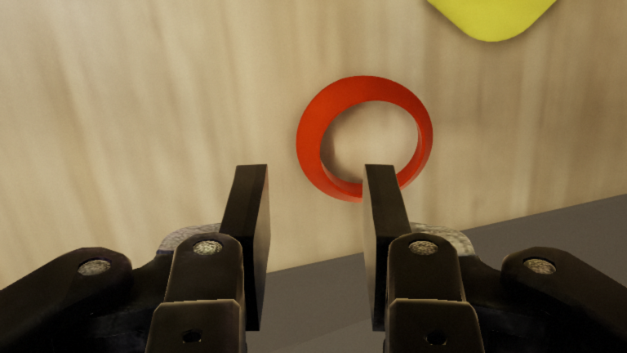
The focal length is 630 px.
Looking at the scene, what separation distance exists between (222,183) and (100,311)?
10.6 centimetres

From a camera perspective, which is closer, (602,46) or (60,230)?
(602,46)

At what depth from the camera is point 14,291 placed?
9.7cm

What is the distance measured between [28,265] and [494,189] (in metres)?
0.164

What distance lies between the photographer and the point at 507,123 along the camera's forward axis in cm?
19.7

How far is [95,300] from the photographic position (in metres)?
0.099

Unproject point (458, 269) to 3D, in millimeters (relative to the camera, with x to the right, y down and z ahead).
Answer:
(24, 15, 104)

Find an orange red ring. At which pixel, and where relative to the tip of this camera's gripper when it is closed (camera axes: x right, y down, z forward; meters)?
(318, 123), offset (0.001, -0.022, 0.033)

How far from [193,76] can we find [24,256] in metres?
0.094

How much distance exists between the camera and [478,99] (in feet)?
0.633

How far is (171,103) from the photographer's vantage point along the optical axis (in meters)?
0.192

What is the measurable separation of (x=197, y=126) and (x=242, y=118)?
0.014 meters

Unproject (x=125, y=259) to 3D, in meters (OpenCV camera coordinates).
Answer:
(-0.032, 0.014, 0.106)

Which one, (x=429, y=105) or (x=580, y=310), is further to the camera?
(x=429, y=105)

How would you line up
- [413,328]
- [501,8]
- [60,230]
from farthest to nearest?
[60,230], [501,8], [413,328]

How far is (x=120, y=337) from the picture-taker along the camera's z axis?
0.107 meters

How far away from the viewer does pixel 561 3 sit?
0.584 feet

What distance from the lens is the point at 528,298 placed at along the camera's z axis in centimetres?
10.1
